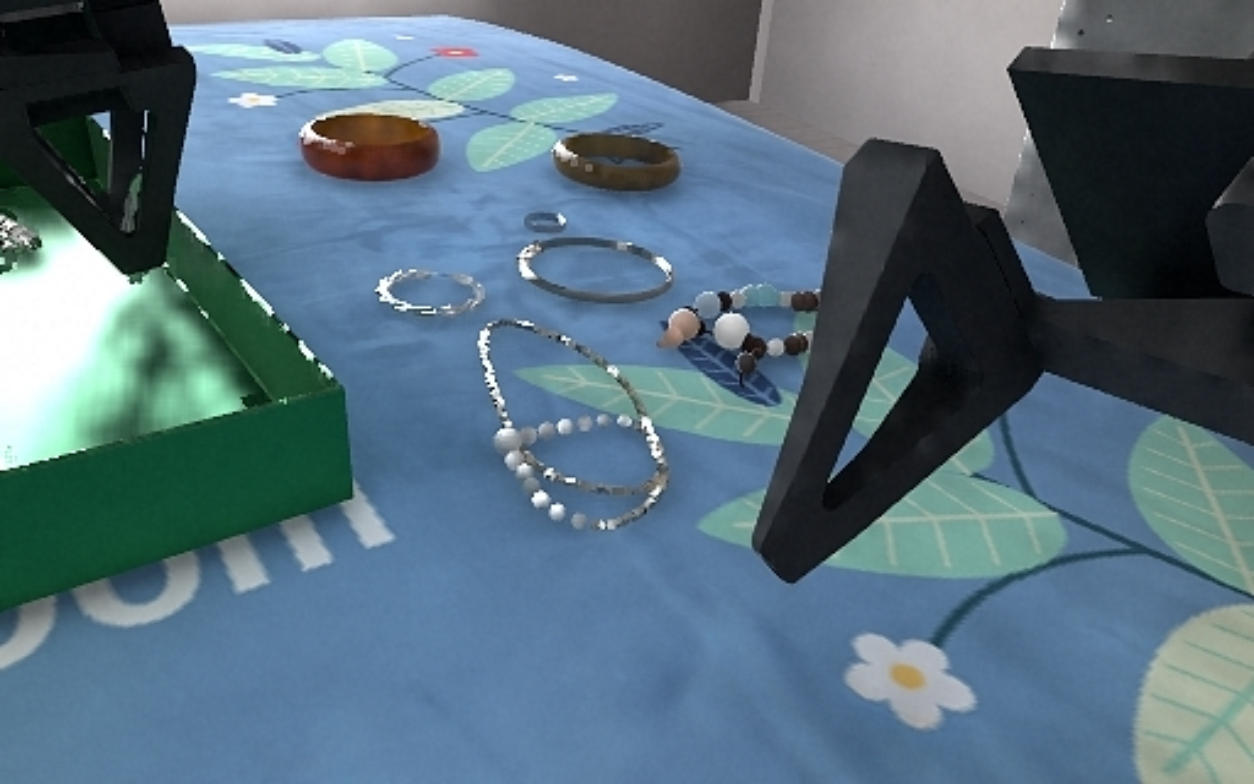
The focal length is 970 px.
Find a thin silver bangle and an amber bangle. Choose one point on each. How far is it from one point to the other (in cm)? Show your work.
Thin silver bangle: at (655, 292), depth ~ 40.8 cm
Amber bangle: at (385, 158), depth ~ 49.4 cm
Offset across the image ~ 15.5 cm
Depth offset = 49.4 - 40.8 = 8.6 cm
Total distance = sqrt(offset across the image**2 + depth offset**2) = sqrt(15.5**2 + 8.6**2) = 17.7 cm
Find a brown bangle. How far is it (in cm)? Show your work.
Location: (596, 145)
Opposite edges: (551, 156), (680, 168)
Size in the image = sqrt((680 - 551)**2 + (168 - 156)**2) = 130 px
Physical size ~ 7.2 cm
Distance from the camera = focal length * physical size / size in the image = 970 * 7.2 / 130 = 53.7 cm
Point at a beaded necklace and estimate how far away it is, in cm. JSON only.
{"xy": [505, 447], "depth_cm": 28.8}
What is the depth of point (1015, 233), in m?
0.737
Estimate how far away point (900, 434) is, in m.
0.195
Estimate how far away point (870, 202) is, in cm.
17.6
